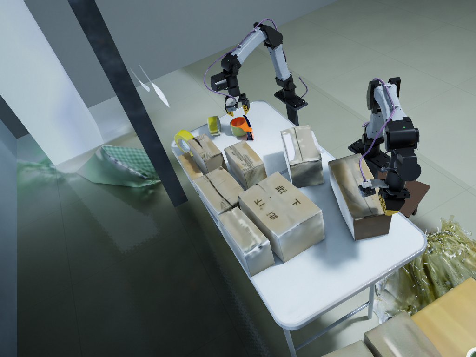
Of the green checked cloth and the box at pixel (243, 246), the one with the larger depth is the green checked cloth.
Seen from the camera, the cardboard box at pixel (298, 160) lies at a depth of 1.4 m.
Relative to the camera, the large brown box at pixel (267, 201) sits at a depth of 1.3 m.
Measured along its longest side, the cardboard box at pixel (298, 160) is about 0.3 m.
